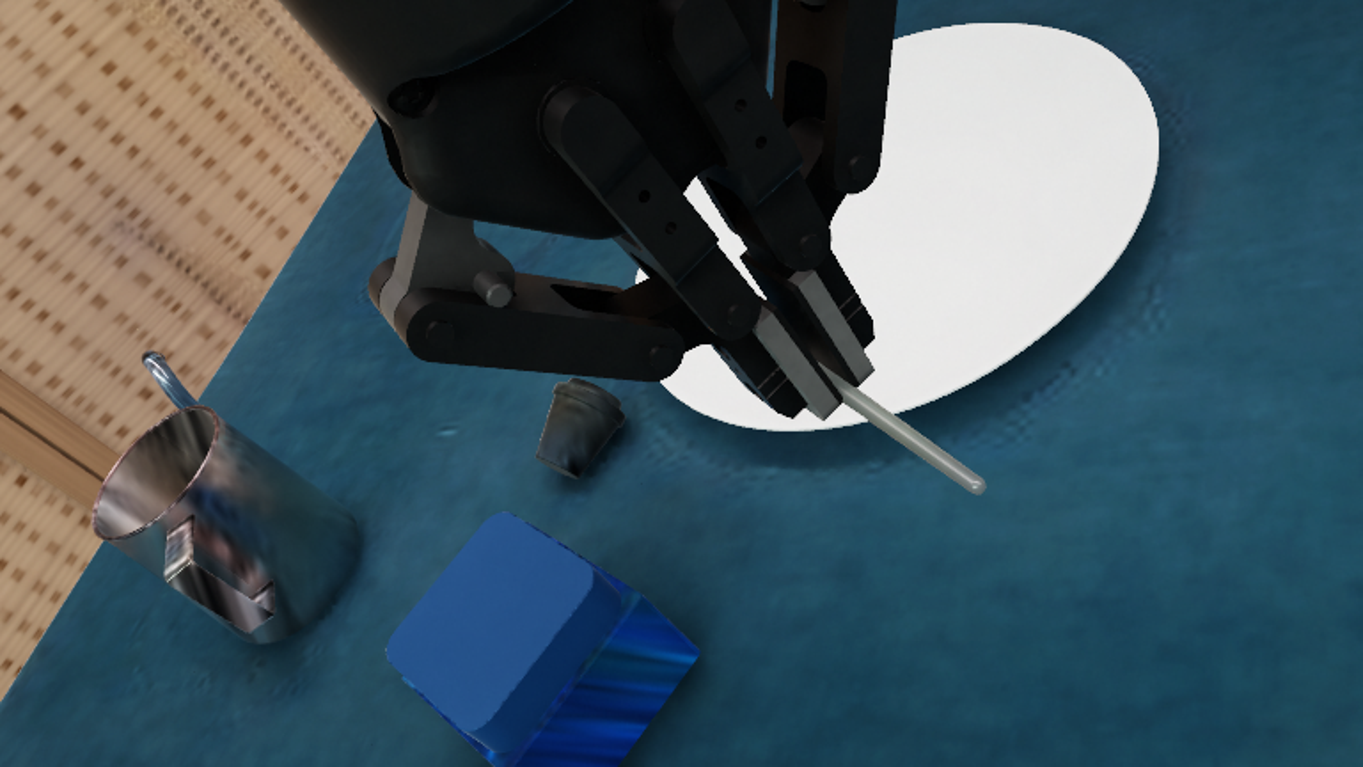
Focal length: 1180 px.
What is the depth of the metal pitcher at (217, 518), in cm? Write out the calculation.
True size: about 10.5 cm
Endpoints: (130, 445), (324, 607)
Size in pixels = sqrt((324 - 130)^2 + (607 - 445)^2) = 253 px
Depth = focal length * true size / size in pixels = 1180 * 10.5 / 253 = 49.0 cm
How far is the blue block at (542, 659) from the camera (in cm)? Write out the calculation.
True size: about 8.2 cm
Endpoints: (440, 575), (638, 738)
Size in pixels = sqrt((638 - 440)^2 + (738 - 575)^2) = 256 px
Depth = focal length * true size / size in pixels = 1180 * 8.2 / 256 = 37.8 cm
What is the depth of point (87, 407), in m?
1.224
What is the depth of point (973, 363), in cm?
38.0
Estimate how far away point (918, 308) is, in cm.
42.6
